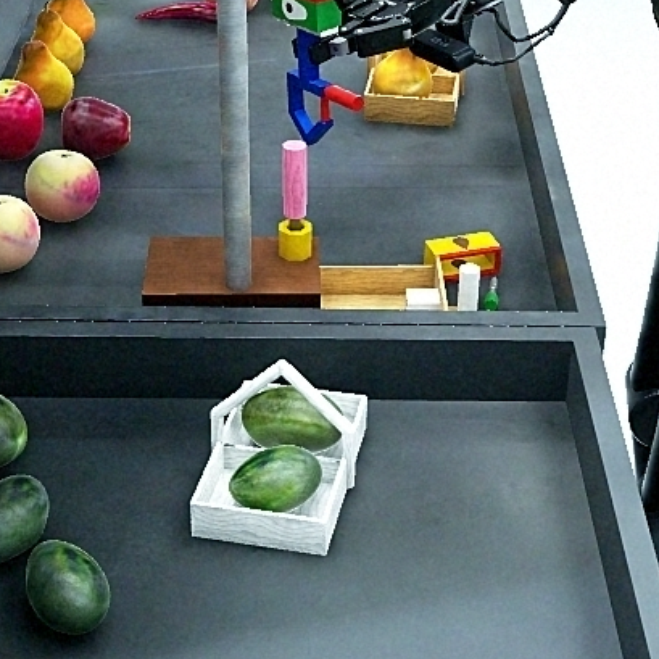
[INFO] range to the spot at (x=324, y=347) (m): 1.45
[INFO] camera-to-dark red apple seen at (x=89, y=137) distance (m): 1.84
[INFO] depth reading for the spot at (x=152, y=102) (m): 2.03
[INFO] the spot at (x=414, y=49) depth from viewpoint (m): 1.74
